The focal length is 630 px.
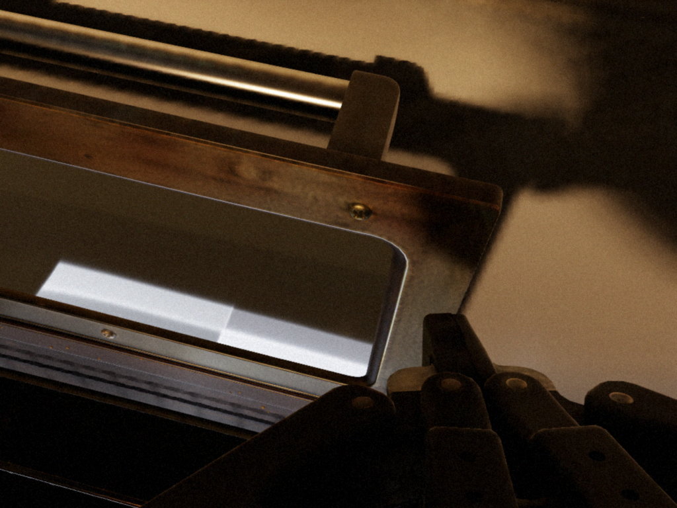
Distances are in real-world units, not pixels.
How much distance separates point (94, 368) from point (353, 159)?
302mm

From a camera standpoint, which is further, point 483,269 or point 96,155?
point 483,269

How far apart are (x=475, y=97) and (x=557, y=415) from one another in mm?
164

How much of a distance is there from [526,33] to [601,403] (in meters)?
0.15

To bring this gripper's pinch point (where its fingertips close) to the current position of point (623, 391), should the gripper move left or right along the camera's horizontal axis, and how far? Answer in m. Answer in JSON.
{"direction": "right", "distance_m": 0.027}

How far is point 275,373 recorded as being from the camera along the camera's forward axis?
339 mm

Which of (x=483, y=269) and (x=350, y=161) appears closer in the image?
(x=350, y=161)

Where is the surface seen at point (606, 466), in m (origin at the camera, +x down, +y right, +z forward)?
(0.031, 0.039, 0.092)

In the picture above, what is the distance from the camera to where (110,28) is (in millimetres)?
263

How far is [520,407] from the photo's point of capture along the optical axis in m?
0.12

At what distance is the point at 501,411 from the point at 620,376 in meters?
0.33

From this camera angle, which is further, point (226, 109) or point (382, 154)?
point (226, 109)

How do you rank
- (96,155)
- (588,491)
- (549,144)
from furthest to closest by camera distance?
(549,144), (96,155), (588,491)

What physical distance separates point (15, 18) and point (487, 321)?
29.3 cm

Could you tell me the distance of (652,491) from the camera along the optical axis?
3.40 inches

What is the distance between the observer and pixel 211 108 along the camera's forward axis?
0.946ft

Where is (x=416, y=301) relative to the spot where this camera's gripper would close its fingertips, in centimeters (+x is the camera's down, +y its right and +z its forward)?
(-0.7, 0.2, 7.0)

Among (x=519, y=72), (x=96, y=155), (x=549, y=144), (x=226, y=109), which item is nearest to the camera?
(x=96, y=155)

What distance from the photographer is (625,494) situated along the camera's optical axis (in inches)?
3.42

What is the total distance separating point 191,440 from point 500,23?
415 millimetres

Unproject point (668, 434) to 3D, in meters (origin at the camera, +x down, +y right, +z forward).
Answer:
(0.031, 0.057, 0.109)

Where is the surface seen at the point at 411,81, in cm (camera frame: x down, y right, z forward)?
(-6.8, 2.9, 24.9)

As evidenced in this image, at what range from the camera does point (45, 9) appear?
0.26m

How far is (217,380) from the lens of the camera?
1.204 ft

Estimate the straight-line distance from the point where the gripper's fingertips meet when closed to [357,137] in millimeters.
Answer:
76

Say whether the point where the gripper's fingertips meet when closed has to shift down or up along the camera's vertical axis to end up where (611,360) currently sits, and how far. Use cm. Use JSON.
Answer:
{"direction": "down", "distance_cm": 4.1}

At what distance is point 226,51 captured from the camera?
0.848ft
